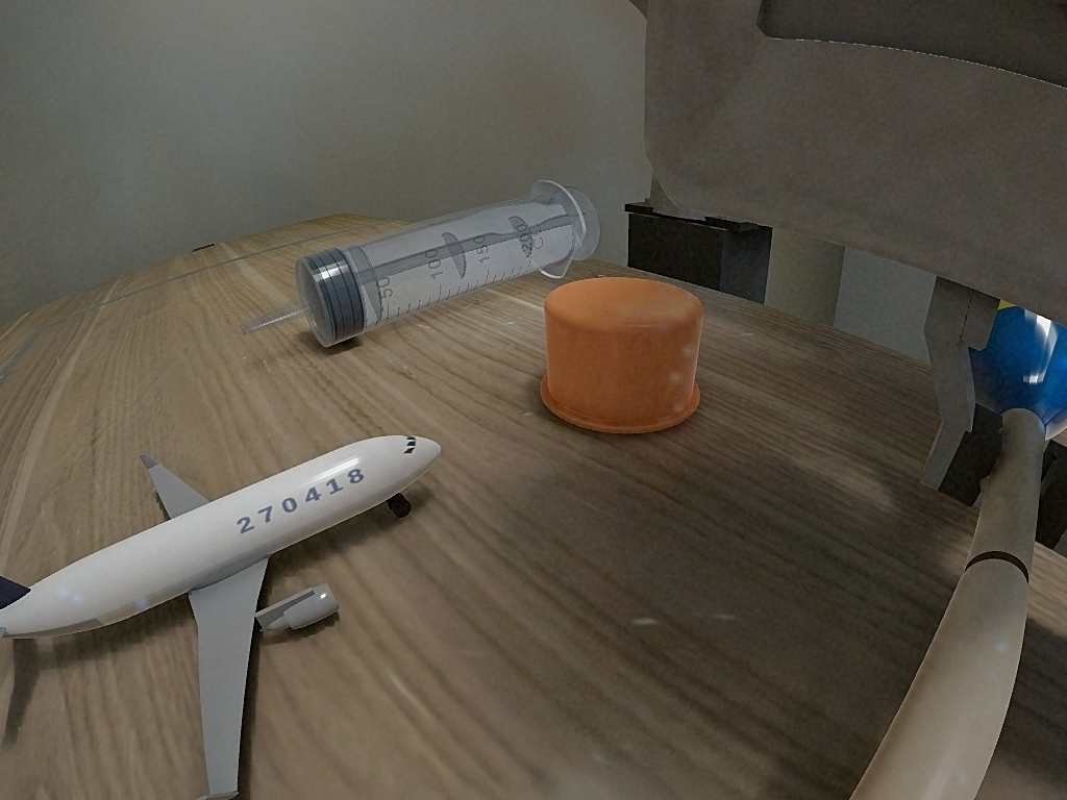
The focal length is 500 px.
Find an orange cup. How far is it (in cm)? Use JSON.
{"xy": [635, 345], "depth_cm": 15.1}
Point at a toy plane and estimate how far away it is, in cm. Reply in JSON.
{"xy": [217, 535], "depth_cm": 9.4}
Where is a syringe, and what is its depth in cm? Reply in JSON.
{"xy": [535, 231], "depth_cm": 28.1}
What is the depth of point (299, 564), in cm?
11.7
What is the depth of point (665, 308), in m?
0.161
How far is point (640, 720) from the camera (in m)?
0.080
